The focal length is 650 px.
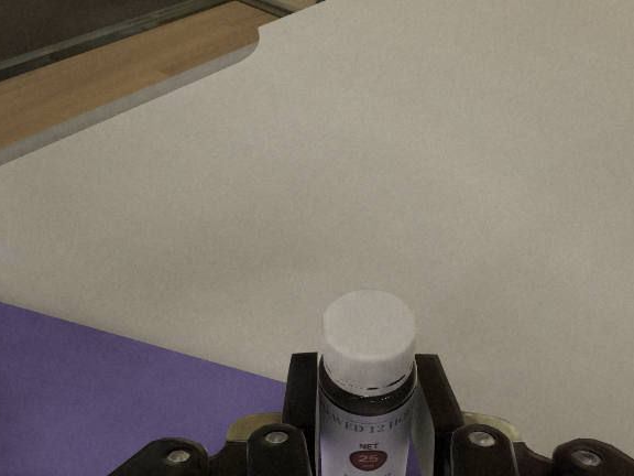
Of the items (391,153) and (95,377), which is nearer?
(95,377)

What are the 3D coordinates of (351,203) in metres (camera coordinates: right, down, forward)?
(0.019, -0.019, 0.353)

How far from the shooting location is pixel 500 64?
48.9 cm

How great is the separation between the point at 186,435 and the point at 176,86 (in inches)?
10.95

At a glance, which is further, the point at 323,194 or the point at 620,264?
the point at 323,194

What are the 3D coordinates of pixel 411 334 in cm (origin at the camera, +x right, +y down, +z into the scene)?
(2.0, 2.1, 13.9)

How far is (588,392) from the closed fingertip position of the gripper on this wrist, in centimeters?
13.5

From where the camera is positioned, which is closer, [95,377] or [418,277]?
[95,377]

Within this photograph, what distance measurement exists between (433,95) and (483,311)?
203 mm

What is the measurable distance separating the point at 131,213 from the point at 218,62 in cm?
18.7

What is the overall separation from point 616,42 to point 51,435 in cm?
50.6

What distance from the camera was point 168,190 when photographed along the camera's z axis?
357 mm

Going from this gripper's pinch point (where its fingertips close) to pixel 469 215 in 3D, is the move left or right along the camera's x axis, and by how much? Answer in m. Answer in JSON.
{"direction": "right", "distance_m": 0.070}

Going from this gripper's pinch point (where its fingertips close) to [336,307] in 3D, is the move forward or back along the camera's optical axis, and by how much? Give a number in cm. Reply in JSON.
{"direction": "back", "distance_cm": 2.7}

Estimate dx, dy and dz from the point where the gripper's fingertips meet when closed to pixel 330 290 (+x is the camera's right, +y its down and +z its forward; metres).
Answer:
(-0.006, -0.015, 0.129)

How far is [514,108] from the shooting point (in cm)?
43.8

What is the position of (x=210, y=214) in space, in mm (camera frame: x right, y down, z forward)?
(-56, -13, 342)

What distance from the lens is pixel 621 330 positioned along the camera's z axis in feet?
0.947

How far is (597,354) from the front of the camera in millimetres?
278

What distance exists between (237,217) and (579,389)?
0.602 ft

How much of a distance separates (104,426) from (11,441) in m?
0.032

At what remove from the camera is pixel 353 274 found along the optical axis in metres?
0.310

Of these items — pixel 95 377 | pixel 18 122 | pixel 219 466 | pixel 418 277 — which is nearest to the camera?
pixel 219 466

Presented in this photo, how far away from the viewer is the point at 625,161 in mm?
393

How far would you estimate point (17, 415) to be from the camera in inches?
9.59

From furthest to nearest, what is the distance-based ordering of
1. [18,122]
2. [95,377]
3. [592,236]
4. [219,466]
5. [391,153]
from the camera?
1. [18,122]
2. [391,153]
3. [592,236]
4. [95,377]
5. [219,466]

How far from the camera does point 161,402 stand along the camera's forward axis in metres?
0.249
